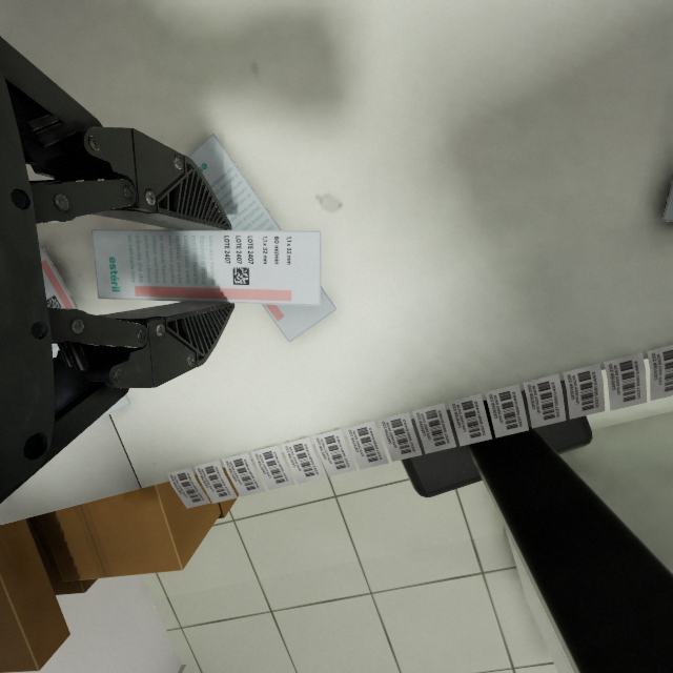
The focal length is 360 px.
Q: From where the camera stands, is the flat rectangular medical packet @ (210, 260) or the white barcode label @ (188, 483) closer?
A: the flat rectangular medical packet
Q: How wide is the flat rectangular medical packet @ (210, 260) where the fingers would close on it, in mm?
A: ~36 mm
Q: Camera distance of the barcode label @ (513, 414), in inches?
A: ~8.8 in
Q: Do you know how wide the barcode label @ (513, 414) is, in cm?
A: ~2.0 cm
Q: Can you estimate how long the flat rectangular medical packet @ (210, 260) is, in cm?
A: ~12.4 cm
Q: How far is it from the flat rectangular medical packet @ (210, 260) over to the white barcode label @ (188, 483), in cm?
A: ~16.8 cm
